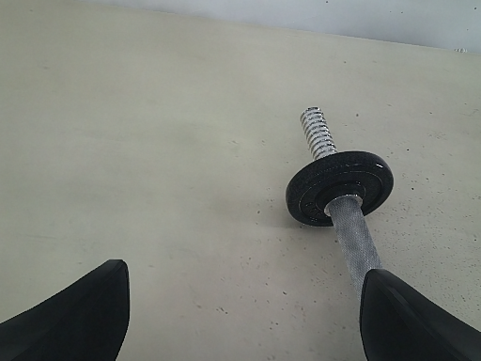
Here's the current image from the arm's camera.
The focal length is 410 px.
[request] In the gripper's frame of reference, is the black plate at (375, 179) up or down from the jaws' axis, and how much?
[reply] 3.0 cm down
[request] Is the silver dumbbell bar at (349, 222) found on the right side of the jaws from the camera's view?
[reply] yes
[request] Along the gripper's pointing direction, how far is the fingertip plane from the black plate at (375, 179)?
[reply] 22.5 cm
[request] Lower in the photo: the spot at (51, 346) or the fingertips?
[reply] the spot at (51, 346)
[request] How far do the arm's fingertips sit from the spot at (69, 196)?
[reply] 30.6 cm
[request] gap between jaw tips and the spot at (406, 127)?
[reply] 44.3 cm
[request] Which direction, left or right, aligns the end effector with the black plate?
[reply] right
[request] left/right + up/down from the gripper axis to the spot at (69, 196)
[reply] 16.7 cm to the left, 5.7 cm down
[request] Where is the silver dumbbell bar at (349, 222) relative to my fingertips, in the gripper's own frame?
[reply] 8.2 cm to the right, 5.9 cm down, 20.0 cm forward
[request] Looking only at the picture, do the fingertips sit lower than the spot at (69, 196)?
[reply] yes
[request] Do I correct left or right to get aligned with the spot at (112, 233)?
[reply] left
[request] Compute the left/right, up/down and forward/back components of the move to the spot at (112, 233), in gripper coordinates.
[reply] 12.0 cm to the left, 8.2 cm down, 22.4 cm forward
